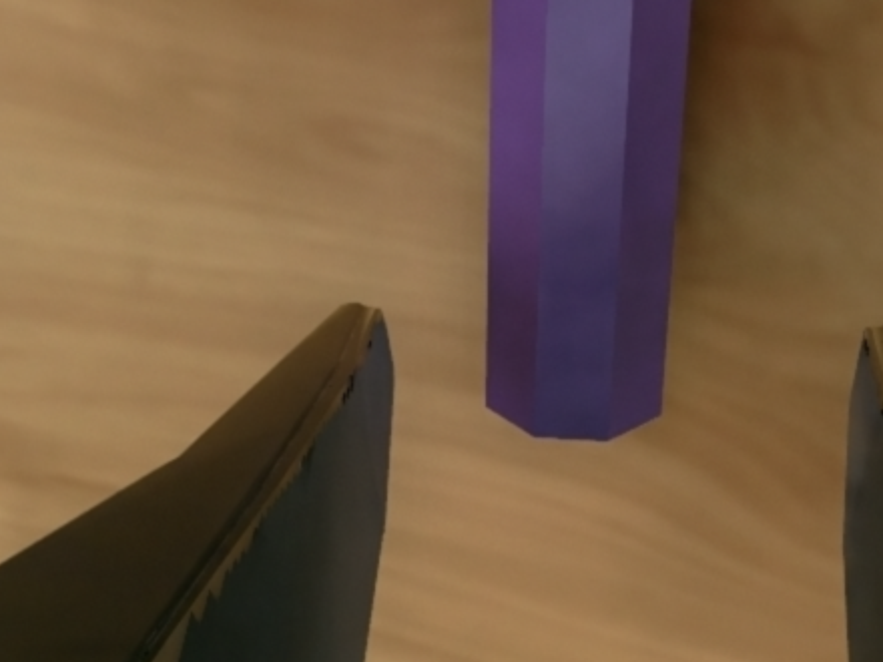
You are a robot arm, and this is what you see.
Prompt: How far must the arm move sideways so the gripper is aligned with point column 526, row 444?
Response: left by 0.8 centimetres

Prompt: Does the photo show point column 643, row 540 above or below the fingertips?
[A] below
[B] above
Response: A

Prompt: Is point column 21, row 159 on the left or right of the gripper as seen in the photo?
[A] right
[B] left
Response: B

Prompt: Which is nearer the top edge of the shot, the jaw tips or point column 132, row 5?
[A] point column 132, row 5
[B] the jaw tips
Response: A

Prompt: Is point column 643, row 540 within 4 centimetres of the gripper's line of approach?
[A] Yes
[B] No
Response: B

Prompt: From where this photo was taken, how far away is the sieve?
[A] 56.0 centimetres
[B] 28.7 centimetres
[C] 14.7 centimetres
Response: C

